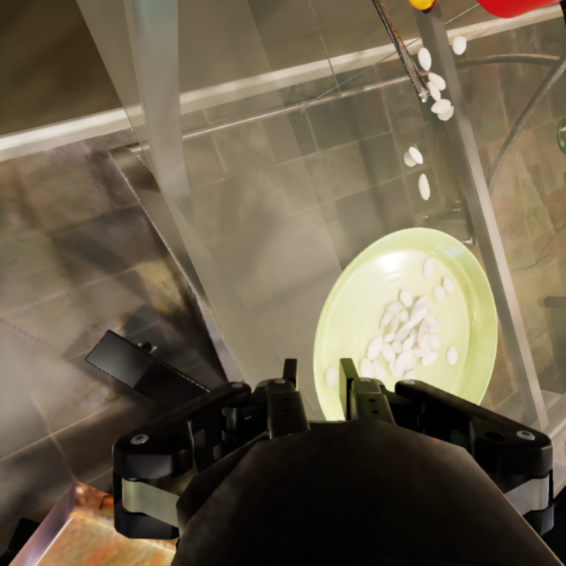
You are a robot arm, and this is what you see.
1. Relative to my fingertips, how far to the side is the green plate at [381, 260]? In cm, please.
5.4 centimeters right, more or less.
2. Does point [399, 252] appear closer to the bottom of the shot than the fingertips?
No.
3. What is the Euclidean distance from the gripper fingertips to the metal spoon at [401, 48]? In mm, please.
258 millimeters, roughly.
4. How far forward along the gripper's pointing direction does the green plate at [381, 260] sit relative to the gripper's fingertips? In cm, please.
Close to 8.1 centimeters.
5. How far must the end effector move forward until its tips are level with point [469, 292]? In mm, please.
Something like 120 millimeters.
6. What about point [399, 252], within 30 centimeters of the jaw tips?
yes
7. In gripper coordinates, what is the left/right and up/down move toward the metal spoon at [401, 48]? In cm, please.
You'd move 7.0 centimeters right and 23.4 centimeters up.
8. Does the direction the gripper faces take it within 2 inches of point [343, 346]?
yes
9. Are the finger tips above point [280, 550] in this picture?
Yes.
